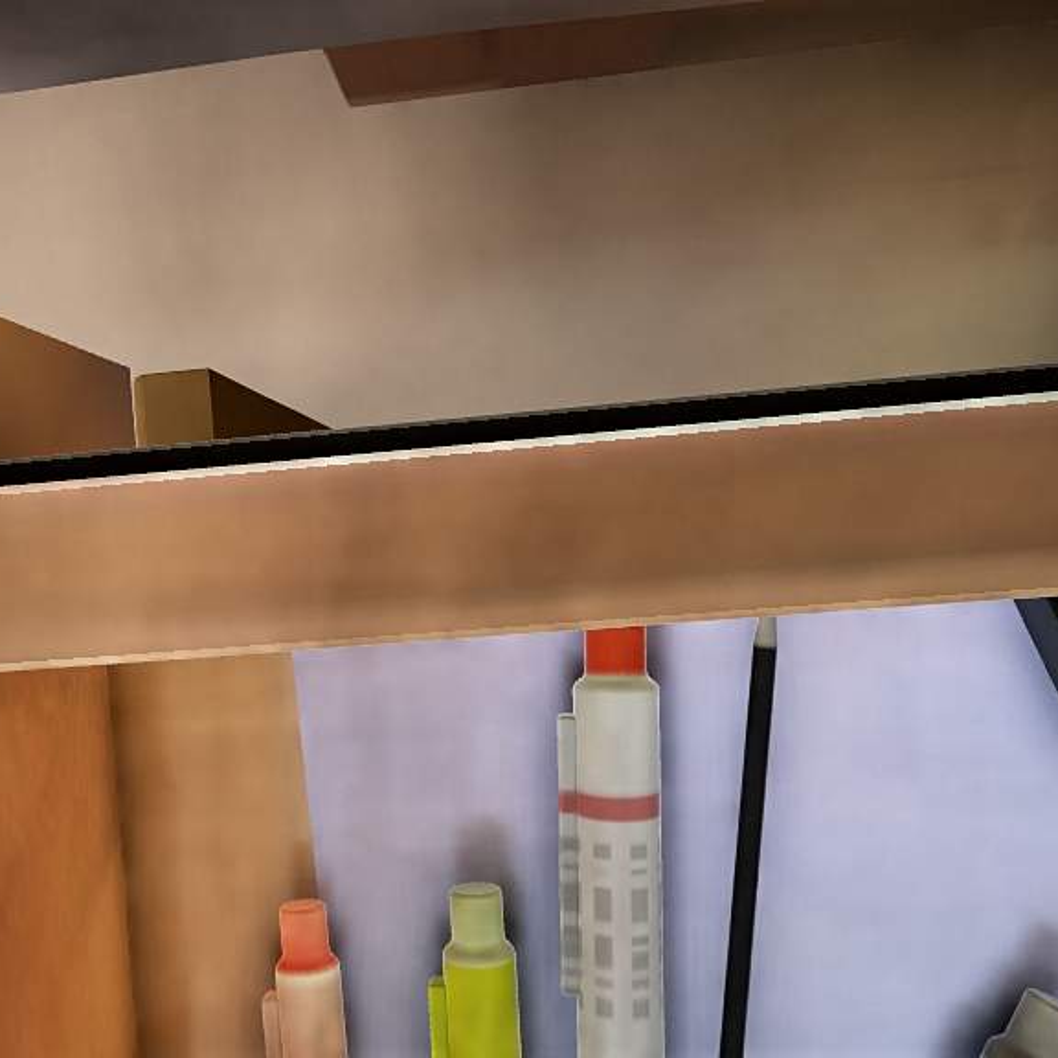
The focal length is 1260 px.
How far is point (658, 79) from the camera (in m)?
0.663
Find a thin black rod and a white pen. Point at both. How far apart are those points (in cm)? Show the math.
Thin black rod: at (730, 1022), depth ≈ 16.4 cm
White pen: at (608, 1003), depth ≈ 15.8 cm
Offset across the image ≈ 1.7 cm
Depth offset = 16.4 - 15.8 = 0.6 cm
Distance = sqrt(offset across the image^2 + depth offset^2) = sqrt(1.7^2 + 0.6^2) = 1.8 cm
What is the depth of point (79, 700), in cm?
16.9
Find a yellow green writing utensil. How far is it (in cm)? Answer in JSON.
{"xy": [465, 994], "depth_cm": 16.2}
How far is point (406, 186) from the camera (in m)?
0.679
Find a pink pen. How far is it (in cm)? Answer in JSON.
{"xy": [305, 1012], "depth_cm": 16.7}
